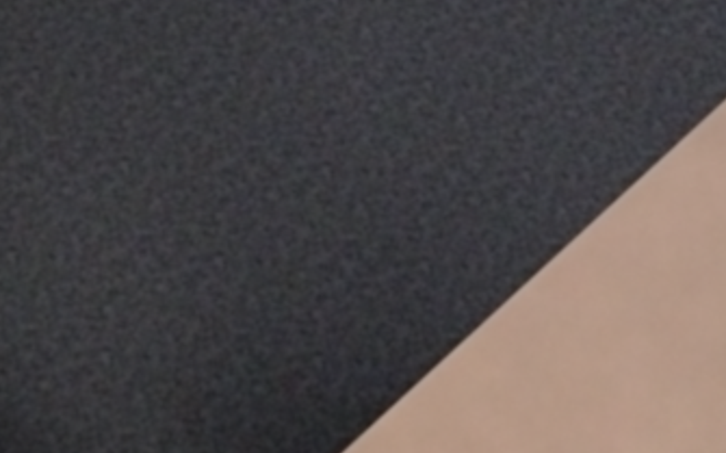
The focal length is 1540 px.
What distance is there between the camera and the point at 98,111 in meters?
1.779

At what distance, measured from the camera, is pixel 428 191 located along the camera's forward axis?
1734mm

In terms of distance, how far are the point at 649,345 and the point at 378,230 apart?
1.230 m

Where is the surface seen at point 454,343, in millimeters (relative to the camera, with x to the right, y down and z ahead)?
(98, 126, 1662)

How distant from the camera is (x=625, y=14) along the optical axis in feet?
5.979

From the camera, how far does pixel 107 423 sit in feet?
5.357

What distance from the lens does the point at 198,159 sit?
69.04 inches

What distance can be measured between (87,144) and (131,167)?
0.193ft

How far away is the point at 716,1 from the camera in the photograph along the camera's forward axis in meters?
1.828

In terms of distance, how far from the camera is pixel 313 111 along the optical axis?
177.6 centimetres

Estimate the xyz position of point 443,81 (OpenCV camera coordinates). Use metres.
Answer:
(0.093, -0.169, 1.789)

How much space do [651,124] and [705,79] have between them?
3.56 inches

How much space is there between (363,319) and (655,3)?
20.85 inches

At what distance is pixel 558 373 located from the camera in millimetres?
485

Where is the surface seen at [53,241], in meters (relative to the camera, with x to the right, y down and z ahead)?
(-0.340, 0.017, 1.716)

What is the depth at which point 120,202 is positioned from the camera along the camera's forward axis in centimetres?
173.4

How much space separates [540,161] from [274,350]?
1.220ft

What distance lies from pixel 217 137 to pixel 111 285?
8.23 inches
